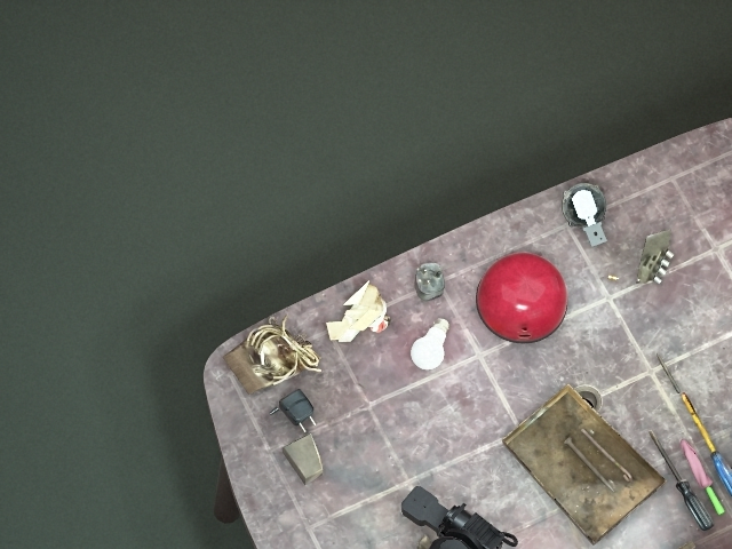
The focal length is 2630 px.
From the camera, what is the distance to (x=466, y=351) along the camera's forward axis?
14.896 feet

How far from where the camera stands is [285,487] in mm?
4426

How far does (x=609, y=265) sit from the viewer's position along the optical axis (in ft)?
15.15

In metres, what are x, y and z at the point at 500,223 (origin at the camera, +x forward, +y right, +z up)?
(4.640, 0.237, 0.090)

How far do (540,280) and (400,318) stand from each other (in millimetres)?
252

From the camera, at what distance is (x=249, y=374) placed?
4.48 metres

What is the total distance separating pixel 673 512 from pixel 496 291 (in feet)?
1.58

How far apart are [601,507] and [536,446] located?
15.0 cm

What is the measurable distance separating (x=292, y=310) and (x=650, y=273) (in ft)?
2.07

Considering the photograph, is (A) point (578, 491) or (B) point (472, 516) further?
(A) point (578, 491)

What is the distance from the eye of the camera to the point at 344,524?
4406mm

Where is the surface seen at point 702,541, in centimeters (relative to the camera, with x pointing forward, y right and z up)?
(442.7, 56.7, -45.0)

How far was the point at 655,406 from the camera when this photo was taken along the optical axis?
4.52 metres

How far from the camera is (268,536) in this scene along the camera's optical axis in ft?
14.40

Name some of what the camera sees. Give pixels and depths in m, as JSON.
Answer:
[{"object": "blue handled screwdriver", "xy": [726, 480], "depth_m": 4.451}, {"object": "round dark grey housing", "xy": [575, 207], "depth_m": 4.618}, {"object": "red dome", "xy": [520, 292], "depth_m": 4.498}, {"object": "metal tray", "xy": [549, 446], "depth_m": 4.474}]

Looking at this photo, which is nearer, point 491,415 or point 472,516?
point 472,516

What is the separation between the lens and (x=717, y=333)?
457.9cm

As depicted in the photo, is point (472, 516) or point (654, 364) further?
point (654, 364)
